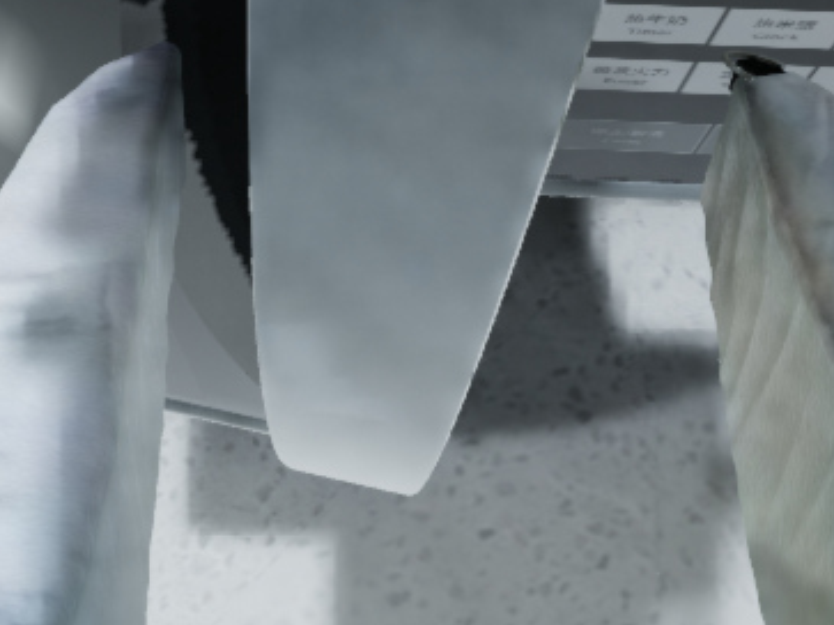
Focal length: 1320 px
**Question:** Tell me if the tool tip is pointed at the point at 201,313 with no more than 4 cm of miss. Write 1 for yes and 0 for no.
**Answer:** 0

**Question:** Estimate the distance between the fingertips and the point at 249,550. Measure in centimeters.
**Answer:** approximately 21.6 cm

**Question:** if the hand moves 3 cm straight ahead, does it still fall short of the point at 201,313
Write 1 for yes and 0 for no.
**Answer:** 1

